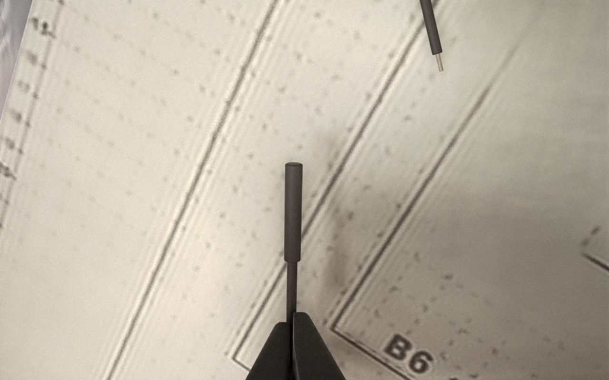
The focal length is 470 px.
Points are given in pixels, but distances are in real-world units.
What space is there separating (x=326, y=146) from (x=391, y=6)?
36mm

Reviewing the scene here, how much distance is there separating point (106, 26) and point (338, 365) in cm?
11.6

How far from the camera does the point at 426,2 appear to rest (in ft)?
0.339

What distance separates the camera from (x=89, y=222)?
149 millimetres

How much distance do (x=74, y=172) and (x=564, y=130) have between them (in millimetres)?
137

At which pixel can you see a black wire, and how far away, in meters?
(429, 14), 0.104 meters

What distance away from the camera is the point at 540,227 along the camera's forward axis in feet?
0.359

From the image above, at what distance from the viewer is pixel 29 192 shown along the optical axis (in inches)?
6.05

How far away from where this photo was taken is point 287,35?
116 millimetres

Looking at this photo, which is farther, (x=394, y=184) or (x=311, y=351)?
(x=394, y=184)

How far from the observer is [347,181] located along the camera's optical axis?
0.395 ft

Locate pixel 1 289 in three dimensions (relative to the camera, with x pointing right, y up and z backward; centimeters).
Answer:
(-11.0, -3.6, -16.9)

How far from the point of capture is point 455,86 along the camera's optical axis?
107 mm

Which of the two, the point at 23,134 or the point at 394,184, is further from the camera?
the point at 23,134

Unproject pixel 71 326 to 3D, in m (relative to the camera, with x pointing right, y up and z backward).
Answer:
(-0.081, -0.048, -0.163)

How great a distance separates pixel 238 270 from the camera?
0.136 m

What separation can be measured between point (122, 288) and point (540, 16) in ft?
0.457

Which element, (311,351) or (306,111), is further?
(306,111)
